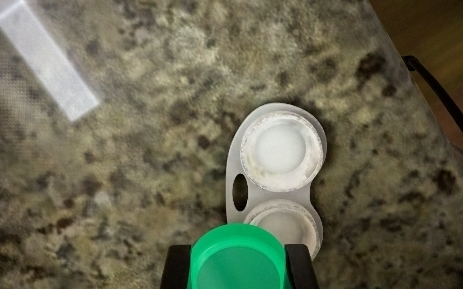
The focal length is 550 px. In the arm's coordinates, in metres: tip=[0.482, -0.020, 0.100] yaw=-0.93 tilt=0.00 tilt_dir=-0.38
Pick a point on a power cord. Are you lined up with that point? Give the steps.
Power cord: at (434, 84)
Spot straight below the gripper: (237, 229)
Offset right in the image ≈ 0.150 m
Offset up in the image ≈ 0.015 m
Image right, in the arm's axes = (cos(yaw), sin(yaw)) = (cos(-0.93), sin(-0.93)) = (0.598, -0.802)
Image up, in the arm's axes = (-sin(yaw), cos(yaw)) = (0.802, 0.598)
Move = offset right · image right + offset up · image up = 0.150 · (0.598, -0.802) + 0.015 · (0.802, 0.598) = (0.102, -0.111) m
New position = tip + move = (0.482, -0.020) + (0.102, -0.111) = (0.584, -0.131) m
Length of the move = √(0.102² + (-0.111)²) = 0.151 m
Lined up (within 0.02 m)? 0.151 ≥ 0.02, so no
